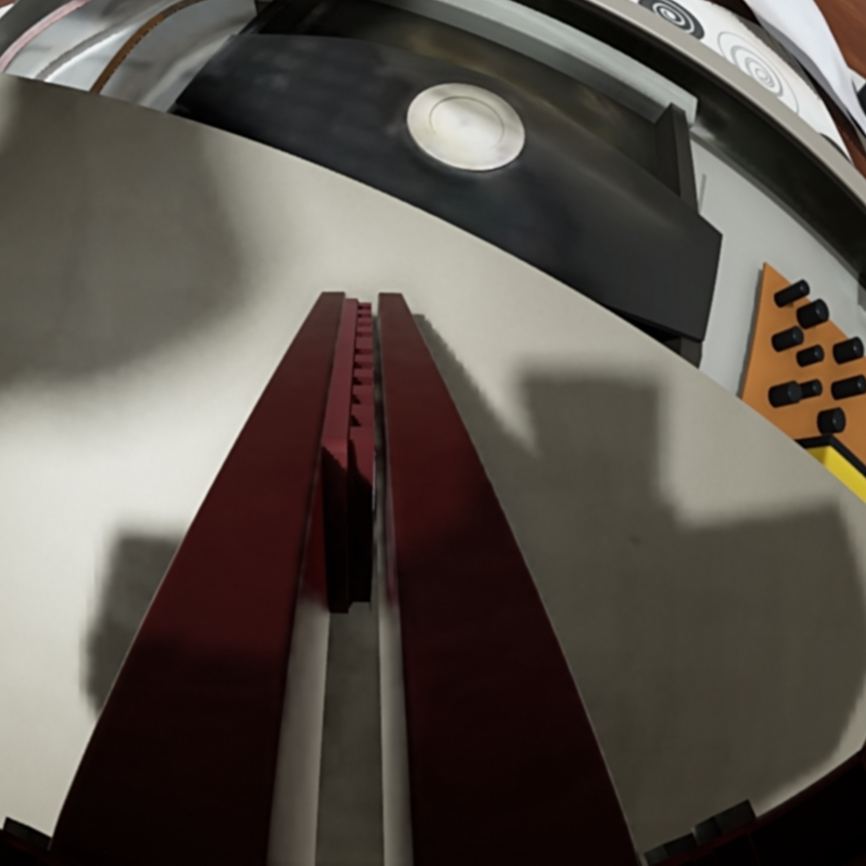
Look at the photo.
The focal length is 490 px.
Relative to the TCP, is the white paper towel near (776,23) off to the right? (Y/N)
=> Y.
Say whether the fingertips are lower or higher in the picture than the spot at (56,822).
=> Higher.
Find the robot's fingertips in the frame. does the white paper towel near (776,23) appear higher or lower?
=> Higher.
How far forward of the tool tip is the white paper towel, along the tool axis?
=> 15.1cm.
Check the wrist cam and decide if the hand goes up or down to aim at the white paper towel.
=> Up.
